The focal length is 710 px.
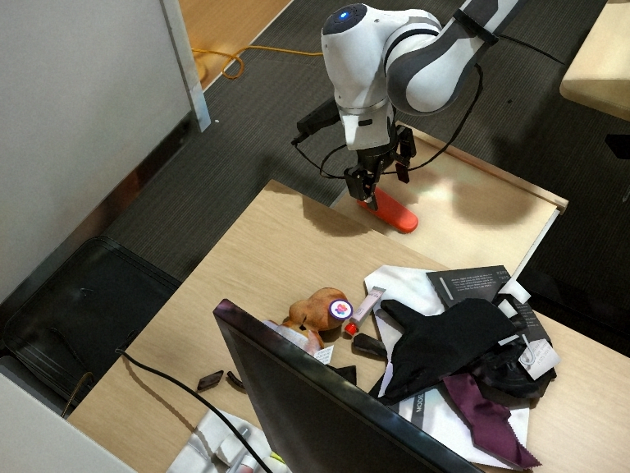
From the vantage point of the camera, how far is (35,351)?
5.538 ft

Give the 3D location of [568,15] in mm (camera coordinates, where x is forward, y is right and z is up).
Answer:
(2550, 905, 790)

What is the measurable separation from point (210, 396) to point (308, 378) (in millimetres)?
570

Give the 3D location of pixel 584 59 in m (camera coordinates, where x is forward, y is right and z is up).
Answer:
(1.289, 0.487, 0.319)

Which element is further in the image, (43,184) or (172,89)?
(172,89)

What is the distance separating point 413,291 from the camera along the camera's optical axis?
1087 millimetres

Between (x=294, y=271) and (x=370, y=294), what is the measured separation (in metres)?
0.133

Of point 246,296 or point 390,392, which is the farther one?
point 246,296

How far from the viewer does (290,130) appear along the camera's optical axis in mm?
2329

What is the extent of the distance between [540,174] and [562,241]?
0.805 ft

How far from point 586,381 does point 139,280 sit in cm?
113.1

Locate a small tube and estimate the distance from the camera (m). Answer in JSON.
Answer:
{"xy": [357, 315], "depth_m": 1.064}

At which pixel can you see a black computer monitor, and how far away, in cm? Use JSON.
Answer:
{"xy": [308, 399], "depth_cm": 51.4}

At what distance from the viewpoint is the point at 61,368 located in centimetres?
165.8

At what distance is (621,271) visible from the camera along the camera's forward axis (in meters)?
1.965

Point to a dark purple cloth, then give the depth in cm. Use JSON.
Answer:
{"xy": [496, 438], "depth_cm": 95.2}

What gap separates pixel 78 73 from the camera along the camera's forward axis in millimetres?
1784

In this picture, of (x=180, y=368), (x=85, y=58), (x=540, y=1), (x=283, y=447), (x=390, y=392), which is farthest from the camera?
(x=540, y=1)

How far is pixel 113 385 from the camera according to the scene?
3.451ft

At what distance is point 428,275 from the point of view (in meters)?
1.110
